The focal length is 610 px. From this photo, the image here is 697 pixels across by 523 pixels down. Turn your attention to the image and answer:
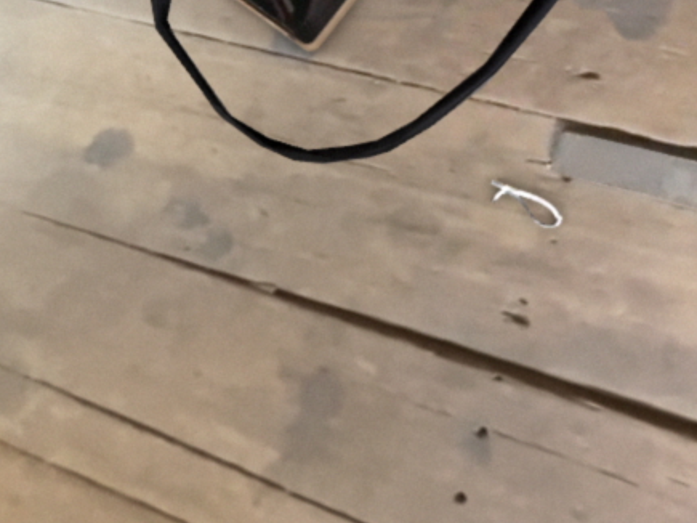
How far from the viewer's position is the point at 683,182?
0.45 m

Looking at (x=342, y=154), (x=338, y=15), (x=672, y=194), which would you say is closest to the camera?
(x=342, y=154)

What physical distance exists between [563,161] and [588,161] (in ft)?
0.07

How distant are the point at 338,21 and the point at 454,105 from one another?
0.41 meters

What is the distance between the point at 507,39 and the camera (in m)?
0.16

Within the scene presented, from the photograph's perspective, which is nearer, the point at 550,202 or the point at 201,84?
the point at 201,84

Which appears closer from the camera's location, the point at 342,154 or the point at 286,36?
the point at 342,154

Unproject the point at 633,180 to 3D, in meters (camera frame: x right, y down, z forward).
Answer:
(0.222, -0.063, 0.457)

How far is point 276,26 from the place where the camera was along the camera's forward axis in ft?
1.83

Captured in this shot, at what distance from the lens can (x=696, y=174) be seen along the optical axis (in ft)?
1.46

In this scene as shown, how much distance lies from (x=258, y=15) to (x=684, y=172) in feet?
1.29

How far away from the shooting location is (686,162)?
44.7cm

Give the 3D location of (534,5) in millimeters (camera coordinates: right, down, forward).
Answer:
(49, -68, 159)

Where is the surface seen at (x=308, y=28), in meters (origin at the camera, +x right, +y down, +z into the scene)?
(-0.034, -0.207, 0.548)

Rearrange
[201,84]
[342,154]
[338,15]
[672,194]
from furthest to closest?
[338,15] → [672,194] → [201,84] → [342,154]

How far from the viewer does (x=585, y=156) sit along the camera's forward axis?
0.47 metres

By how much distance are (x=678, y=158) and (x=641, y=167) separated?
0.091 ft

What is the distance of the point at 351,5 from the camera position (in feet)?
1.80

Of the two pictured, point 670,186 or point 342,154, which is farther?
point 670,186

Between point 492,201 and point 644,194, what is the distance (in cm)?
11.7

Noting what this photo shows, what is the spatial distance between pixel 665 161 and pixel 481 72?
13.99 inches

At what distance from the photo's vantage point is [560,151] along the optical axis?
0.48 m

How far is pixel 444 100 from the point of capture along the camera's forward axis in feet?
0.57
